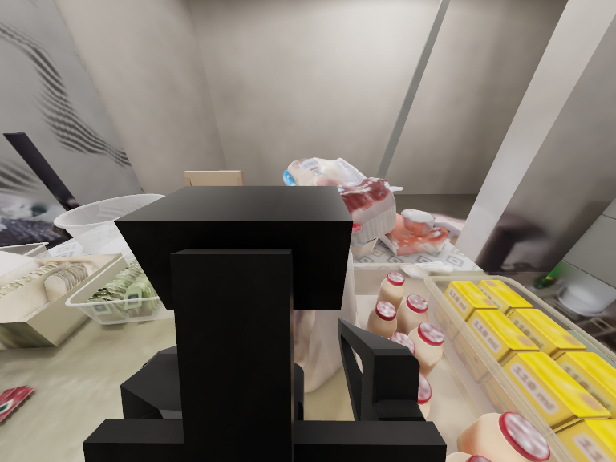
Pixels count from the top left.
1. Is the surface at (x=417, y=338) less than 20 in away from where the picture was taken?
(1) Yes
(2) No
1
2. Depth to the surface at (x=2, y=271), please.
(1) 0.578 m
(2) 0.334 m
2
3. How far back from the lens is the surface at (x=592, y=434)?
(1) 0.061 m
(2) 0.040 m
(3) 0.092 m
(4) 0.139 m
4
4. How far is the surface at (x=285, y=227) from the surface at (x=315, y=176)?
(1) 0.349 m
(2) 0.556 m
1
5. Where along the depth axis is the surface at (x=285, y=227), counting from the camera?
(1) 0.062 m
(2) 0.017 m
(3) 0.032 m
3
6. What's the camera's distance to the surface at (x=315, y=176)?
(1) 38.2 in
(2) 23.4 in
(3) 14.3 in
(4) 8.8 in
3
